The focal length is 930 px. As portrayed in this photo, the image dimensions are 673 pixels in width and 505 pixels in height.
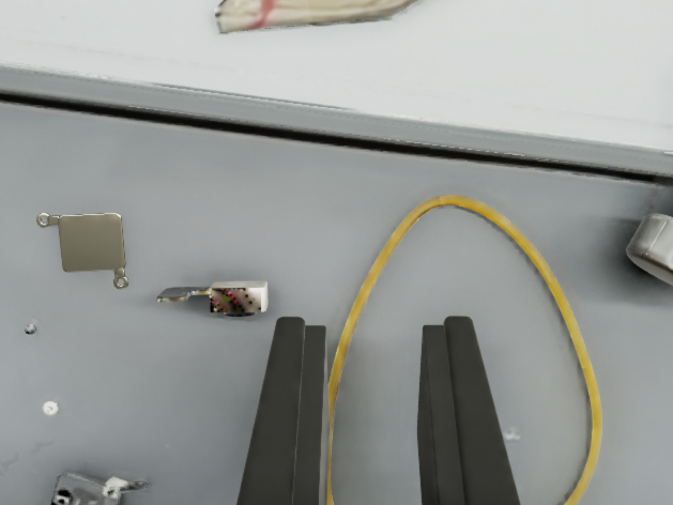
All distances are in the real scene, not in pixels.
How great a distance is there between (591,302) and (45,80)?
106 mm

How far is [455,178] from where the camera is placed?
0.17 metres

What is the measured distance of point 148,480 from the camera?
177 mm

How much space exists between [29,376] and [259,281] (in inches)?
1.85

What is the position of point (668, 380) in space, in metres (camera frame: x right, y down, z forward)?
(0.064, 0.025, 0.178)

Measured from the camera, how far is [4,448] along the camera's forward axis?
176 millimetres

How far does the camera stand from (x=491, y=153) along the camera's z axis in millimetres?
165

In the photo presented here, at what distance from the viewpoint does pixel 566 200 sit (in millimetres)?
174

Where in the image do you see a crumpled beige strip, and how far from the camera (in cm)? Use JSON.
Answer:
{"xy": [284, 4], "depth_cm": 16.8}

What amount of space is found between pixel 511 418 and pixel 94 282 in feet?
0.27

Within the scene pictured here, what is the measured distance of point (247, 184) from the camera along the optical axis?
172 millimetres

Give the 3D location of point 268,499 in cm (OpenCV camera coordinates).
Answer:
(-0.8, 2.9, 10.6)

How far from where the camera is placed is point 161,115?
6.70 inches

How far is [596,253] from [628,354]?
0.02 metres

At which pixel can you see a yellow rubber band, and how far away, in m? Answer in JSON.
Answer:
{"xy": [488, 212], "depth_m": 0.170}

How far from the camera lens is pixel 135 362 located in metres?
0.17

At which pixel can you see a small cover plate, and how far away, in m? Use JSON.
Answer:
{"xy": [97, 250], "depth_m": 0.171}
